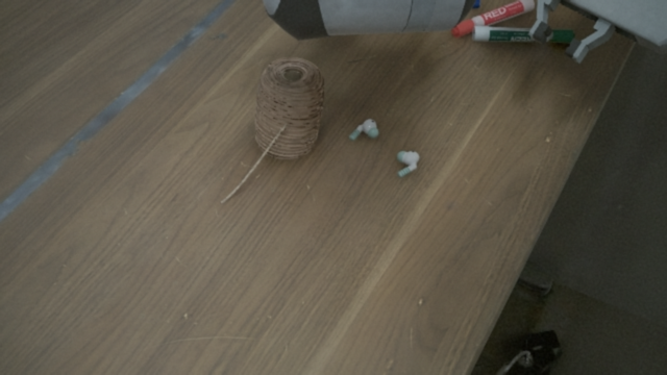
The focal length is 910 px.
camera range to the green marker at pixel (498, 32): 1.102 meters
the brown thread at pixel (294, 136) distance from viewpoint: 0.926 meters
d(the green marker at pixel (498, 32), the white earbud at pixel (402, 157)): 0.257 meters
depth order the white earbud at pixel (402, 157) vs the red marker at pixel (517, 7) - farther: The red marker
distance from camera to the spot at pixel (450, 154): 0.965 meters
